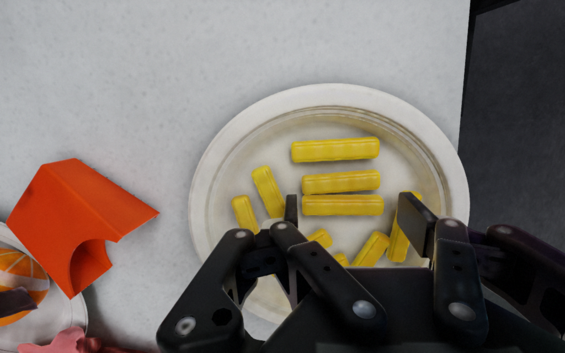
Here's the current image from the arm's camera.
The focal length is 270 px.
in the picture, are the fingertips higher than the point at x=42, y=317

yes

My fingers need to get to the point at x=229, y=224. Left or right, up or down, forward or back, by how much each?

left by 7.9cm; down by 2.2cm; forward by 0.9cm

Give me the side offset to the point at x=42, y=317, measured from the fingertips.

left by 25.4cm

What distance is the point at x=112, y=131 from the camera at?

17.8cm

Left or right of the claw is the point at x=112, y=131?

left

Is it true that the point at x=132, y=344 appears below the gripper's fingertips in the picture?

yes

